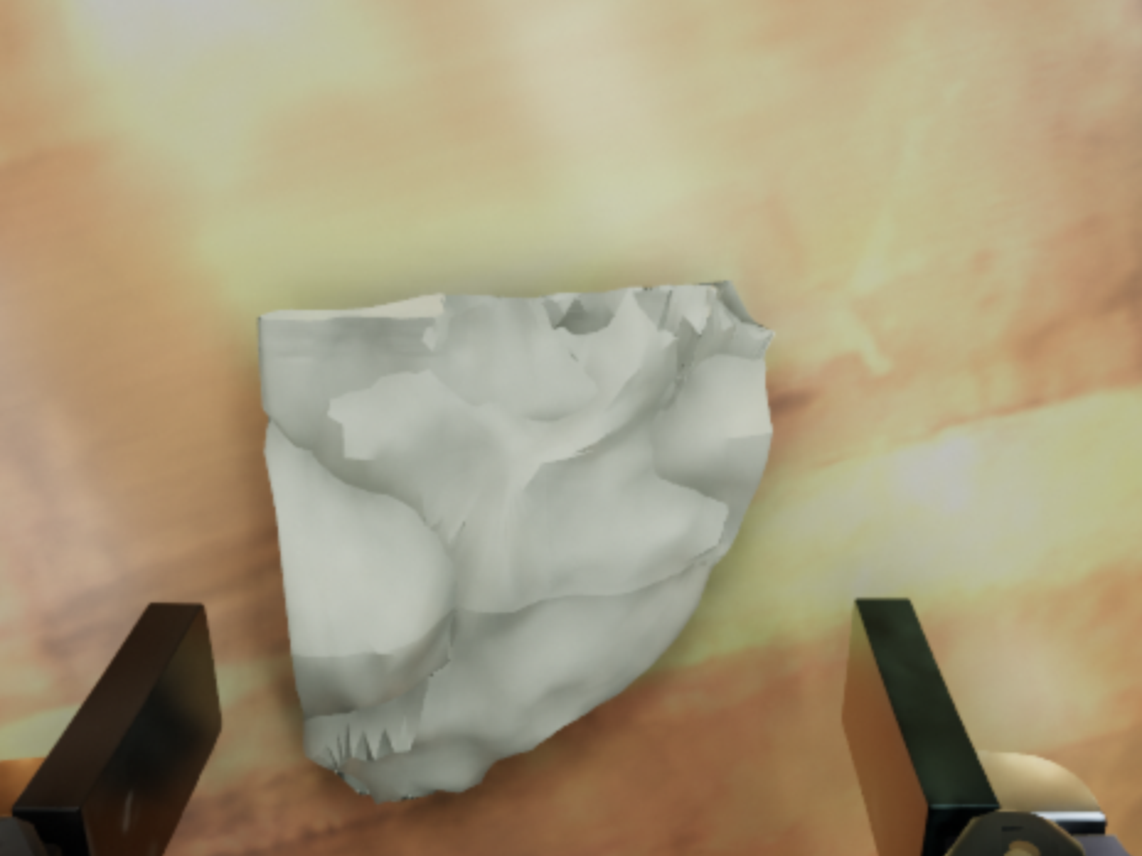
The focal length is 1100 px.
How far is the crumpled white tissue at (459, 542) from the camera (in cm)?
15.5
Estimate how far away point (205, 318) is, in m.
0.166
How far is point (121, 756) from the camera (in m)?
0.120
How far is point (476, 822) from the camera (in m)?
0.175
